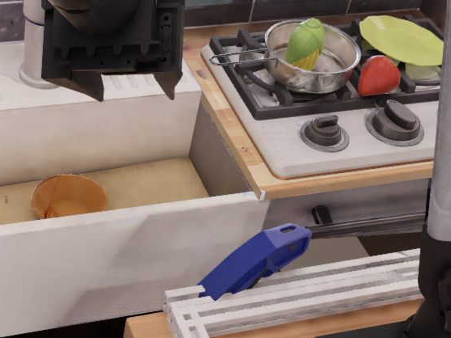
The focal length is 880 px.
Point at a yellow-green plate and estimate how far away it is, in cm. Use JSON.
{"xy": [385, 32], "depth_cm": 96.1}
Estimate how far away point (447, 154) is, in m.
0.531
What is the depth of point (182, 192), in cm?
94.5
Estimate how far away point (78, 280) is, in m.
0.842
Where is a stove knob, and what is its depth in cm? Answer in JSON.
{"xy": [317, 131], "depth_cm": 84.9}
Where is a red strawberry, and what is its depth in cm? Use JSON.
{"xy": [385, 73], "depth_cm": 87.7}
